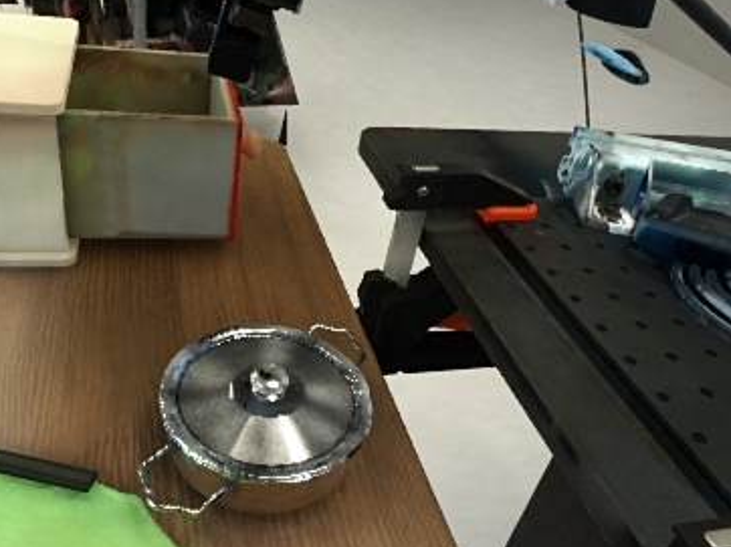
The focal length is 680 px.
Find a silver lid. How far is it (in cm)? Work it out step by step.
Position in the image: (291, 388)
Edges: (159, 402), (371, 402)
Size in pixels = 371 - 159 = 212 px
Actual size: about 9.7 cm
Depth = focal length * actual size / size in pixels = 680 * 9.7 / 212 = 31.1 cm
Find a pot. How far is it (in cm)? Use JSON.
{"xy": [293, 495], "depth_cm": 29.5}
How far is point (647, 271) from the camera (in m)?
0.41
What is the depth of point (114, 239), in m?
0.46
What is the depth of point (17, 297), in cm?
39.6
